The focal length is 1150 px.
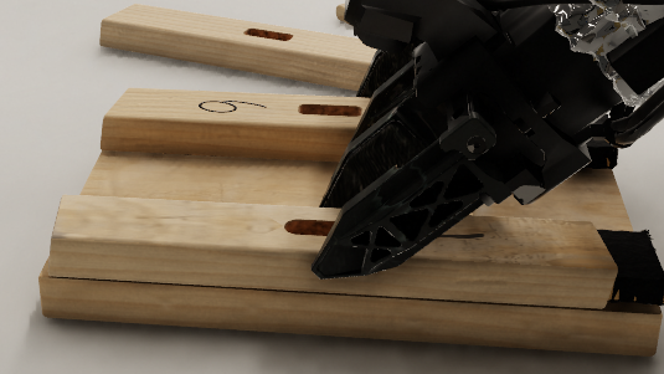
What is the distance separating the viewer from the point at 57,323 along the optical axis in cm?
45.1

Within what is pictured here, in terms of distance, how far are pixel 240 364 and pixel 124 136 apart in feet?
0.480

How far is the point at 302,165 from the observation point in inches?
20.77

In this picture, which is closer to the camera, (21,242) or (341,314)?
(341,314)

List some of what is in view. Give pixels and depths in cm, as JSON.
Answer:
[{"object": "wooden slotted board", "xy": [369, 316], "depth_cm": 44.2}, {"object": "slotted wooden plank", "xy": [313, 121], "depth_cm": 52.6}]

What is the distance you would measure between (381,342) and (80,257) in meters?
0.120

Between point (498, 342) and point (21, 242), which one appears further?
point (21, 242)

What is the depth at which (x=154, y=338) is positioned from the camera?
1.458 feet

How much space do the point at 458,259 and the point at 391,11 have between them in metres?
0.101

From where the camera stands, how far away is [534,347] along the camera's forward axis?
0.444 metres

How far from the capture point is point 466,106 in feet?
1.253

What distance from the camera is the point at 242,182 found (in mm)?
513

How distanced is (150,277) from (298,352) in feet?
0.207

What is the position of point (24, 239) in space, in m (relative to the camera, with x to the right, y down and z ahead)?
(-0.137, 0.023, 0.504)

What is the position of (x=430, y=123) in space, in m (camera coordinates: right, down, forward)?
(0.038, -0.025, 0.448)

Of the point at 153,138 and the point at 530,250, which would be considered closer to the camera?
the point at 530,250

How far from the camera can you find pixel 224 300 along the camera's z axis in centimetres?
44.2

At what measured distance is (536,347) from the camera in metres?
0.444
